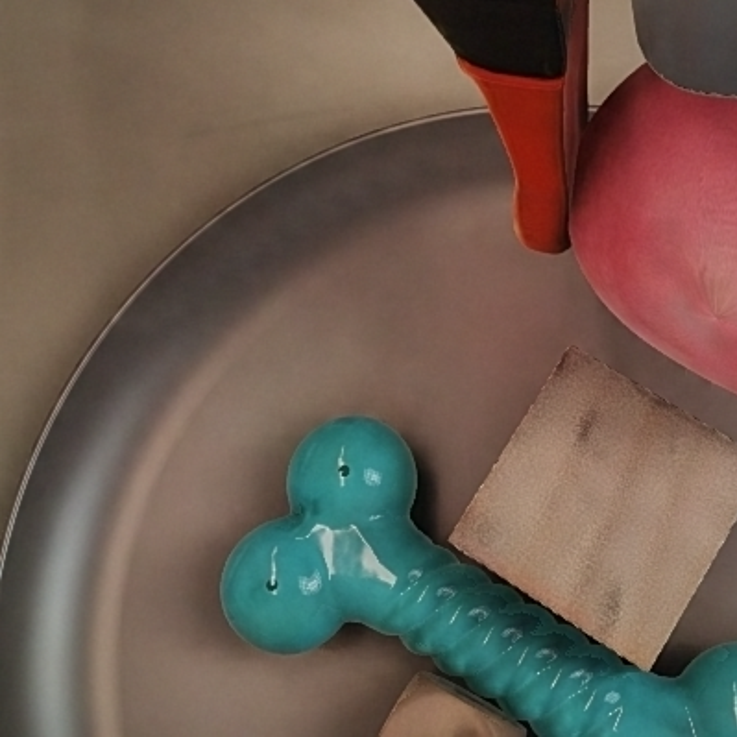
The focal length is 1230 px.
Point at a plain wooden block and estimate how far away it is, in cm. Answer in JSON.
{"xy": [588, 519], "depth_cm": 25.1}
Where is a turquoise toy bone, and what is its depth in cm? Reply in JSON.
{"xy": [392, 569], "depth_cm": 27.5}
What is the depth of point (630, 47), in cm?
33.7
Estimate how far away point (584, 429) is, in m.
0.257
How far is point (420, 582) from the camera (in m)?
0.274
